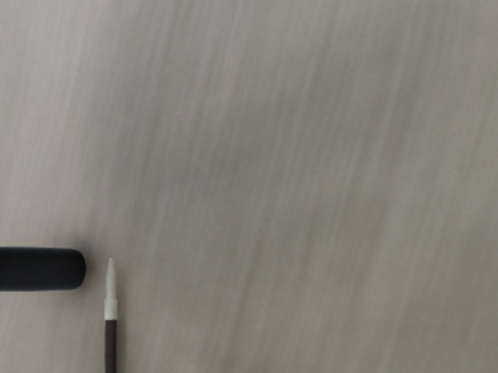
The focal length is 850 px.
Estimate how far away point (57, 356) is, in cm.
22.6
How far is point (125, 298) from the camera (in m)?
0.21
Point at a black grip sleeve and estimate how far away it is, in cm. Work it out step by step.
Position in the image: (7, 261)
Opposite edges: (5, 246), (5, 291)
Apparent size = 291 - 246 = 45 px
Physical size ≈ 1.1 cm
Distance from the camera = focal length · physical size / apparent size = 850 · 1.1 / 45 = 20.8 cm
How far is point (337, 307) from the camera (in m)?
0.17
